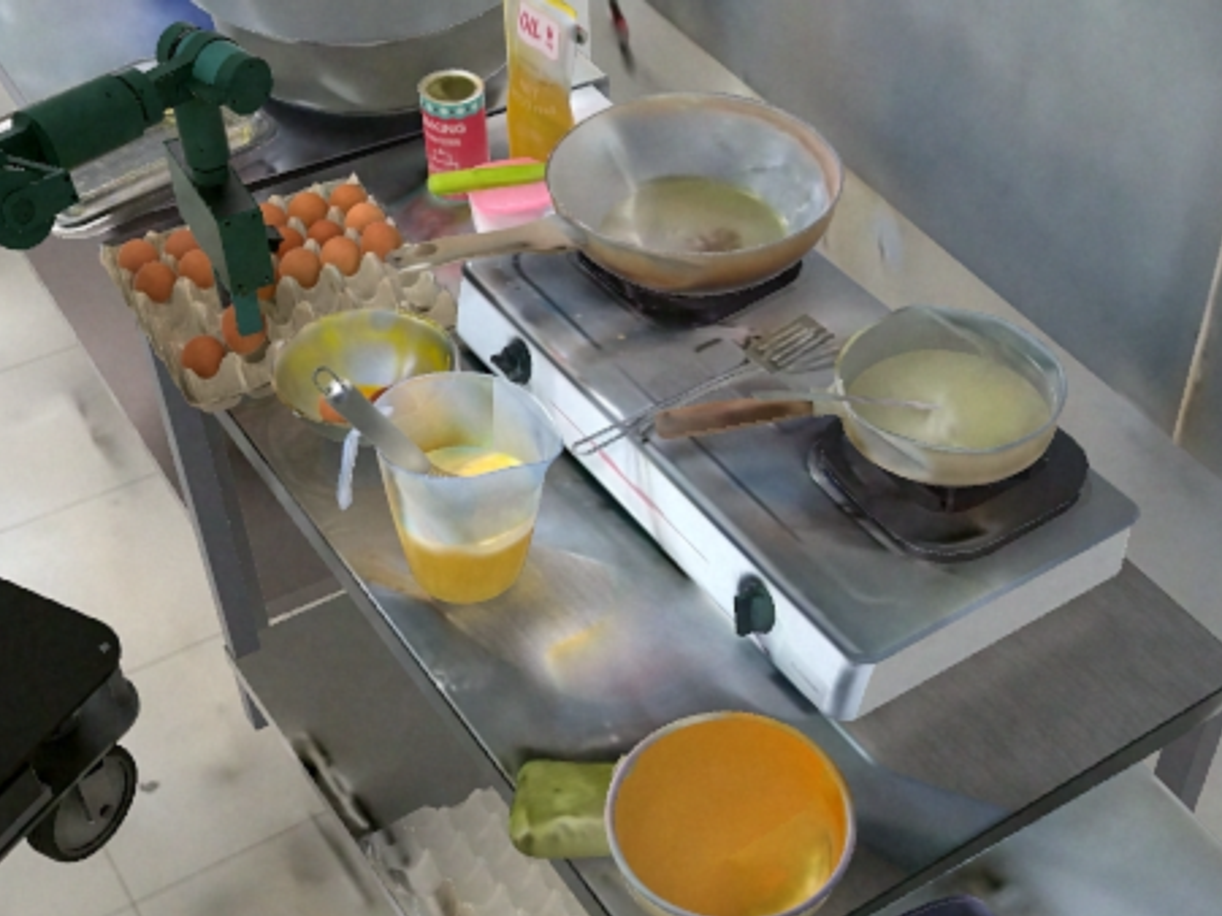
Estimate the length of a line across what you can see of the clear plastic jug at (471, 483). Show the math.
Real size ≈ 21.3 cm
Endpoints: (466, 371), (478, 601)
Apparent size = √((478 - 466)² + (601 - 371)²) = 230 px
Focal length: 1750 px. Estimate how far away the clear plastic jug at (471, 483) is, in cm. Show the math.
Depth = focal length × real size / apparent size = 1750 × 21.3 / 230 = 162.1 cm
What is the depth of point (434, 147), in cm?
203.6
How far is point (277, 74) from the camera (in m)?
2.129
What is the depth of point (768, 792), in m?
1.494
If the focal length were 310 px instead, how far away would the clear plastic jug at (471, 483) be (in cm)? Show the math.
Depth = focal length × real size / apparent size = 310 × 21.3 / 230 = 28.7 cm
